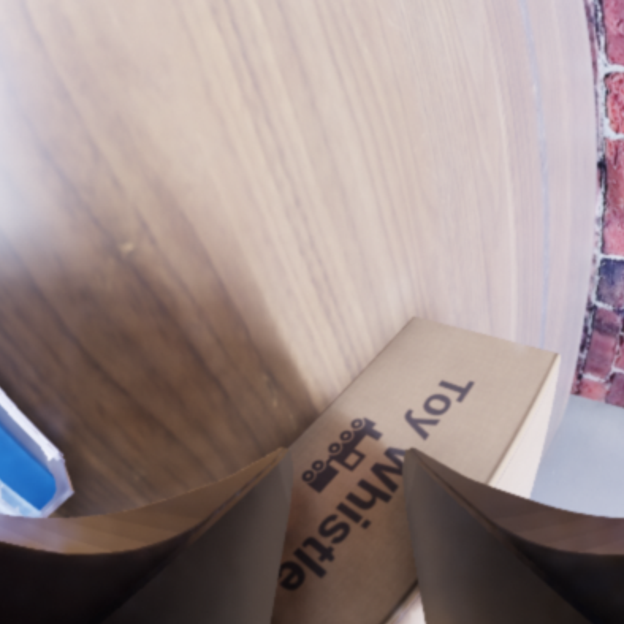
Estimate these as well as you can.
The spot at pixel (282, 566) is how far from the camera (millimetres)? I'd say 98 millimetres.
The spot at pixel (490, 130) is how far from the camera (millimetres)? I'd say 181 millimetres.
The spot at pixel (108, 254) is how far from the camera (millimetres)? I'd say 81 millimetres.
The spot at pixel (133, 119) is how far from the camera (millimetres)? I'd say 75 millimetres.
